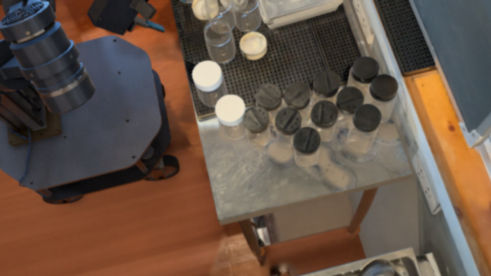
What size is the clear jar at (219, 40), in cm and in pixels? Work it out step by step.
True size ≈ 10.2 cm
Edge pixels: (214, 18), (225, 63)
Size in pixels = √((225 - 214)² + (63 - 18)²) = 46 px
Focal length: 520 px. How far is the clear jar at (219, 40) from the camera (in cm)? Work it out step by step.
Depth = focal length · true size / size in pixels = 520 · 10.2 / 46 = 115.3 cm
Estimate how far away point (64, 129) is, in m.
1.812
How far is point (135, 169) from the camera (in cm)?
188.2
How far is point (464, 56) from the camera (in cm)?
83.0
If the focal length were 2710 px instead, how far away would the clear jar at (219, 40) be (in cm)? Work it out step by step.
Depth = focal length · true size / size in pixels = 2710 · 10.2 / 46 = 600.9 cm
